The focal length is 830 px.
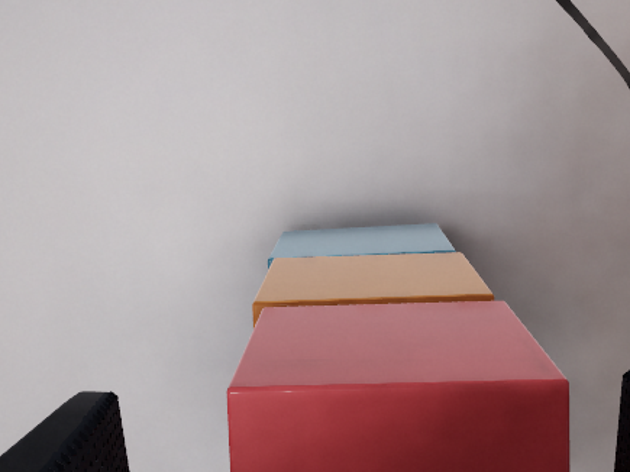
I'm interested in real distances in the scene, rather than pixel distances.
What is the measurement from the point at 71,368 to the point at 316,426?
14.4cm

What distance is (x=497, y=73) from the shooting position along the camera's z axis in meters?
0.21

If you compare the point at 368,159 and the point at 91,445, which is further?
the point at 368,159

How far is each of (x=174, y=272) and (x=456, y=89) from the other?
0.09 metres

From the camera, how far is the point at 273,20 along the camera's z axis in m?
0.21

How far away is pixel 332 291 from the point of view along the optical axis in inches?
5.58

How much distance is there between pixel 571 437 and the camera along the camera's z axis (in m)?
0.22

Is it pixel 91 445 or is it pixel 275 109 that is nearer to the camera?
pixel 91 445

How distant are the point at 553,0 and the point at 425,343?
12.6cm

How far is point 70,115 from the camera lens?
0.21 meters

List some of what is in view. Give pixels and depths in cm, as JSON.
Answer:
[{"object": "orange block", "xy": [426, 280], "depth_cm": 14.8}]

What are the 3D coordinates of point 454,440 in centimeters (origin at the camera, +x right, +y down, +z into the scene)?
(1.6, 2.4, 9.7)

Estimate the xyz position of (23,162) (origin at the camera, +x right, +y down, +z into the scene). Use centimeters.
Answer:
(-7.6, -1.9, 21.6)

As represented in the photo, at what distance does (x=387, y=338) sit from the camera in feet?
0.38

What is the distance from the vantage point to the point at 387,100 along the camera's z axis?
0.687 feet

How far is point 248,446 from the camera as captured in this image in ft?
0.32

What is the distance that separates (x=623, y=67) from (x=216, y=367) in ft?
0.43
